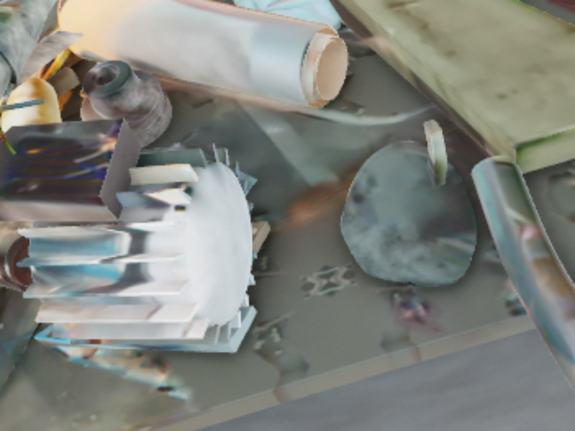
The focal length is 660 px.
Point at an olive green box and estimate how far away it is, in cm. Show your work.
Location: (461, 49)
Endpoints: (466, 132), (523, 3)
Apparent span = √((523 − 466)² + (132 − 3)²) = 141 px
Actual span ≈ 13.0 cm
Distance from the camera = focal length × actual span / apparent span = 660 × 13.0 / 141 = 60.9 cm
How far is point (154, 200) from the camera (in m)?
0.435
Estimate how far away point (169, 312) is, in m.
0.434
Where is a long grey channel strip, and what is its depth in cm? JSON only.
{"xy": [12, 326], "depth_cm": 56.3}
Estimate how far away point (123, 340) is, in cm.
48.0
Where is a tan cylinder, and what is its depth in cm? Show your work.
Location: (205, 56)
Endpoints: (57, 10), (345, 72)
Apparent span = √((345 − 57)² + (72 − 10)²) = 295 px
Actual span ≈ 30.6 cm
Distance from the camera = focal length × actual span / apparent span = 660 × 30.6 / 295 = 68.5 cm
